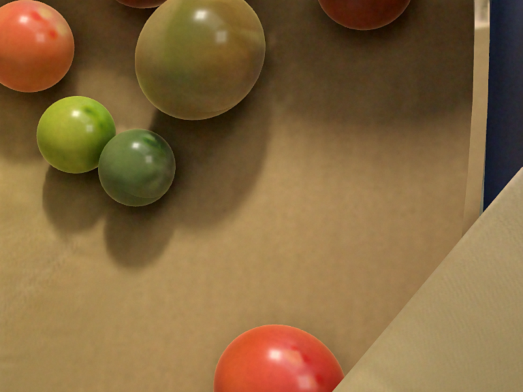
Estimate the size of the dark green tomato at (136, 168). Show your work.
Actual size ≈ 3.2 cm
Opposite edges: (136, 128), (136, 206)
Size in pixels = 206 - 128 = 78 px
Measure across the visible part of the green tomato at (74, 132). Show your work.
Actual size ≈ 3.3 cm
Opposite edges: (54, 167), (93, 100)
Size in pixels = √((93 - 54)² + (167 - 100)²) = 78 px
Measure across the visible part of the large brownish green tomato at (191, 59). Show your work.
Actual size ≈ 5.3 cm
Opposite edges: (134, 59), (264, 59)
Size in pixels = 264 - 134 = 130 px
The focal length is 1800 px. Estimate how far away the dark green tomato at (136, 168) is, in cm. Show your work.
Depth = focal length · actual size / size in pixels = 1800 · 3.2 / 78 = 73.8 cm
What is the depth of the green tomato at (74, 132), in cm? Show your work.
Depth = focal length · actual size / size in pixels = 1800 · 3.3 / 78 = 76.2 cm
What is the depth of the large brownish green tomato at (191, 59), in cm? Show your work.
Depth = focal length · actual size / size in pixels = 1800 · 5.3 / 130 = 73.4 cm
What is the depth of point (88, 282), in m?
0.76
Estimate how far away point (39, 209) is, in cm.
77.5
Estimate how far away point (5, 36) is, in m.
0.77
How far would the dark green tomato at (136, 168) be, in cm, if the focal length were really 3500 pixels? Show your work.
Depth = focal length · actual size / size in pixels = 3500 · 3.2 / 78 = 143.6 cm
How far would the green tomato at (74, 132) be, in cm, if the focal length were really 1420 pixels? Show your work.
Depth = focal length · actual size / size in pixels = 1420 · 3.3 / 78 = 60.1 cm
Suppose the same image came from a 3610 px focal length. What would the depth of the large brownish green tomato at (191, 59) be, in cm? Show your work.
Depth = focal length · actual size / size in pixels = 3610 · 5.3 / 130 = 147.2 cm
